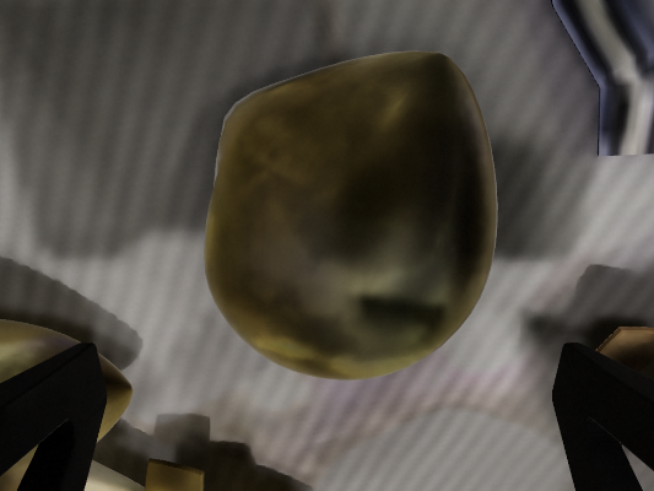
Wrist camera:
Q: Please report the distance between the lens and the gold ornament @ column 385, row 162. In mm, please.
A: 121
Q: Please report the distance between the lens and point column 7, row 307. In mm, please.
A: 173
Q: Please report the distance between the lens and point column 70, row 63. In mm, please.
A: 139
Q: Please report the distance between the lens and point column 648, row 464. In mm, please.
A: 84
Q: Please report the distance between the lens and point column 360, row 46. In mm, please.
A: 136
